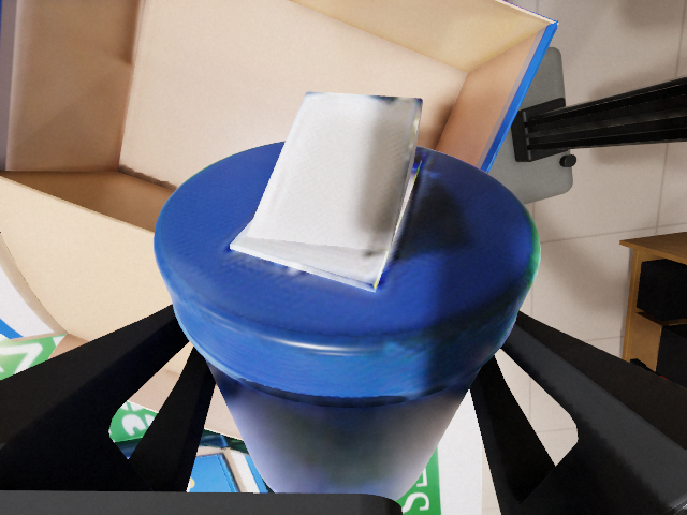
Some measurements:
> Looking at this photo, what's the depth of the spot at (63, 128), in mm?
248 mm
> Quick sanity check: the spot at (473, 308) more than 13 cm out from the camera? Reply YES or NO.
NO
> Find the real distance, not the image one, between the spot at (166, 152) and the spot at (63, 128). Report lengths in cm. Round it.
8 cm
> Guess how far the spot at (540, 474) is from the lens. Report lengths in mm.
85 mm
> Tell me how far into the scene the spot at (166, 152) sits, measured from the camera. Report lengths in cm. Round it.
31 cm
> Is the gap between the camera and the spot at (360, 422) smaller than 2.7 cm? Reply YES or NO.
NO
